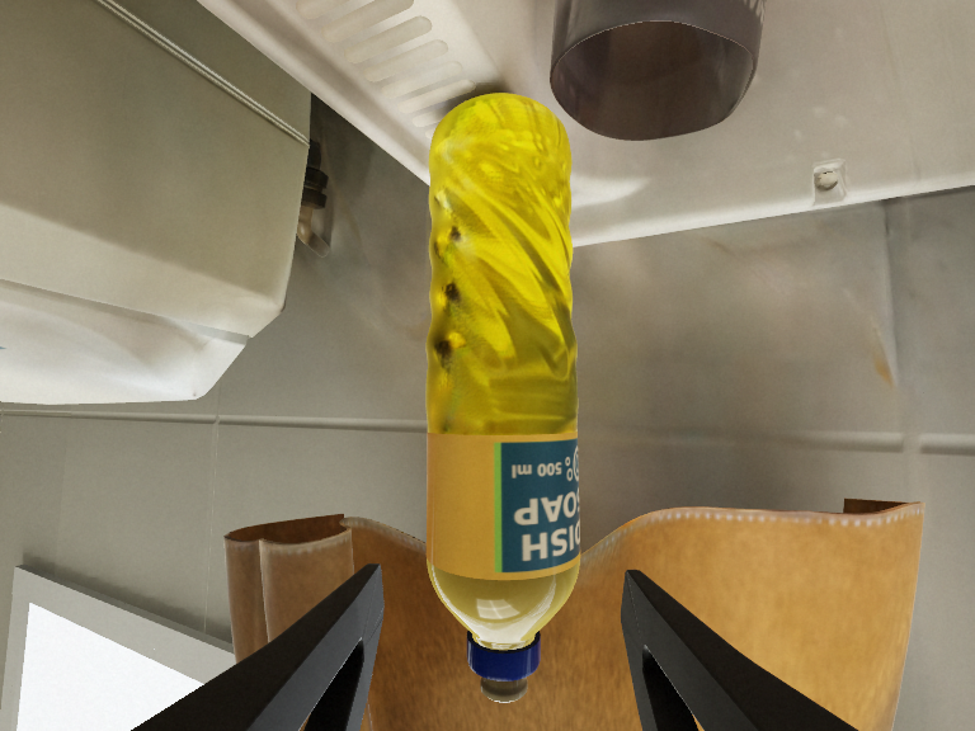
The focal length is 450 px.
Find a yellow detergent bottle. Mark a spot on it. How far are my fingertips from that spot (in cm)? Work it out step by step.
Where the fingertips would meet: pixel (501, 588), depth: about 10.1 cm
Yellow detergent bottle: pixel (486, 141), depth: about 16.7 cm
Ahead = object depth - fingertip depth = 16.7 - 10.1 = 6.6 cm
Right of the fingertips: about -0.3 cm
Down from the fingertips: about -13.5 cm
Straight-line distance = sqrt(ahead^2 + right^2 + down^2) = sqrt(6.6^2 + (-0.3)^2 + (-13.5)^2) = 15.0 cm
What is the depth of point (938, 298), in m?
0.21
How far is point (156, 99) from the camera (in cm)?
21.8
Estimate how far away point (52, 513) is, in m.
0.59
